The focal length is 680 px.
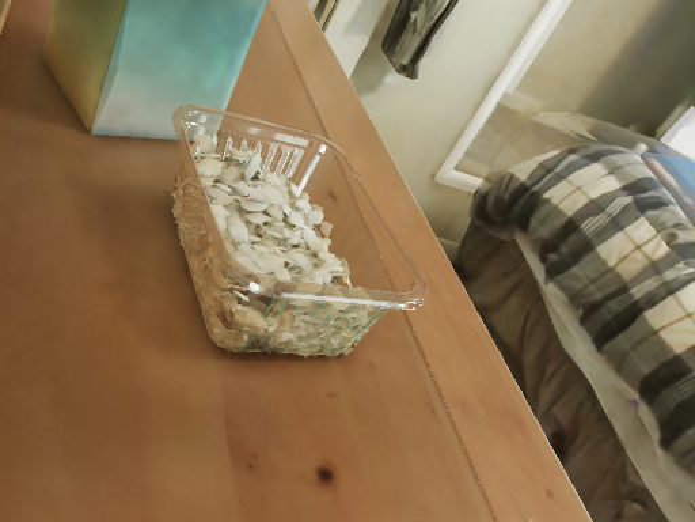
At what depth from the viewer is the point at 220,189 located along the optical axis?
1.501 feet

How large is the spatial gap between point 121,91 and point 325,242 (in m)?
0.187

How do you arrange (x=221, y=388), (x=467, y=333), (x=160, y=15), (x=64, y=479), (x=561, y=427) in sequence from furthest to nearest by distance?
(x=561, y=427), (x=467, y=333), (x=160, y=15), (x=221, y=388), (x=64, y=479)

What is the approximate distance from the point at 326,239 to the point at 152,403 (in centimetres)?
18.7

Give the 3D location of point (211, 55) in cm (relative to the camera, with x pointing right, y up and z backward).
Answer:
(-10.5, 15.8, -52.5)

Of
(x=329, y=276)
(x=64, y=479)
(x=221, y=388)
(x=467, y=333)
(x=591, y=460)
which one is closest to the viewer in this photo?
(x=64, y=479)

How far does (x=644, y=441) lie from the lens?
1.602 m

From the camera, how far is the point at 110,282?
1.315 ft

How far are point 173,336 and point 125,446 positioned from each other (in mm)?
82

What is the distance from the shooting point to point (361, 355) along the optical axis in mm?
454

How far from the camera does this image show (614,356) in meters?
1.706

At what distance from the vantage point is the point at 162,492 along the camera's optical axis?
31.1 cm

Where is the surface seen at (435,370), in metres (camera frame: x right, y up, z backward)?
(0.061, -0.077, -0.477)

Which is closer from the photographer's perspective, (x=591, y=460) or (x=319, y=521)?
(x=319, y=521)

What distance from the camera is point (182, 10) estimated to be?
0.484m

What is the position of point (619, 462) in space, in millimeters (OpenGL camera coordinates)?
(668, -495, -1672)

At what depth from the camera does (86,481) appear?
0.299m

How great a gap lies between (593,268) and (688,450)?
0.524 m

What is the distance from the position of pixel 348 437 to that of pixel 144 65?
0.304 metres

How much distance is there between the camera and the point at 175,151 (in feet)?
1.797

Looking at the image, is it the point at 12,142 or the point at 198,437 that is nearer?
the point at 198,437

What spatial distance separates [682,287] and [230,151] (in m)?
1.434
